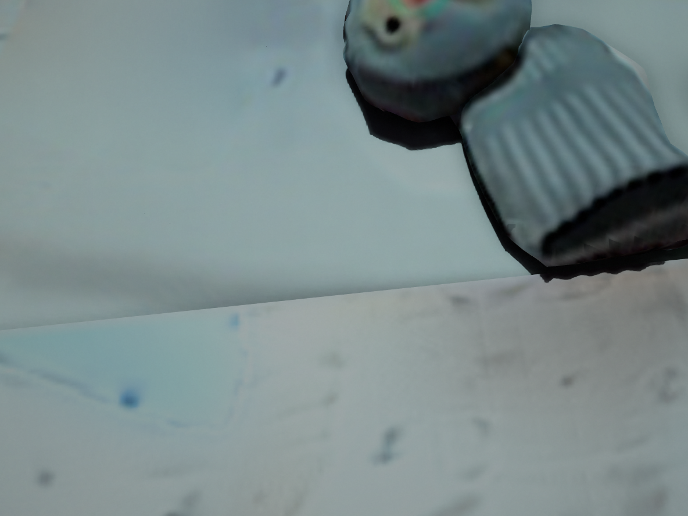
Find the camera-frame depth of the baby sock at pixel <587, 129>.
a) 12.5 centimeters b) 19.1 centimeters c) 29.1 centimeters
b)

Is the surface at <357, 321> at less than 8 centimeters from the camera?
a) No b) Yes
a)

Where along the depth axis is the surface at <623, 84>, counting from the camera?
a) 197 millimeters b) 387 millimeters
a)

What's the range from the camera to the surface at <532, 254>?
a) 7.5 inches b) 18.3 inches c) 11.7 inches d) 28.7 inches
a)

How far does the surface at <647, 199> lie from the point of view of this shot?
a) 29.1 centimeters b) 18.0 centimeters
b)

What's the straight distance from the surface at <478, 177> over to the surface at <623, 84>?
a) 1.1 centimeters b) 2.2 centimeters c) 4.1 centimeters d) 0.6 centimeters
c)

